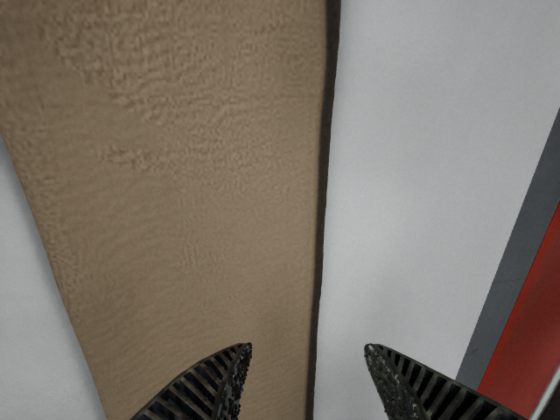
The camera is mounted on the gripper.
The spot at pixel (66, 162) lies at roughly 16.4 centimeters from the camera.
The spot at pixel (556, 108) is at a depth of 26.8 centimeters.
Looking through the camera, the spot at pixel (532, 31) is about 23.2 centimeters away.
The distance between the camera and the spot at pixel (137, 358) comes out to 22.0 centimeters.
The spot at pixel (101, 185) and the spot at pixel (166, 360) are 13.7 centimeters apart.
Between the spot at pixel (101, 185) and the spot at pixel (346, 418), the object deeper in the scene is the spot at pixel (346, 418).
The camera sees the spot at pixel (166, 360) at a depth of 23.5 centimeters.
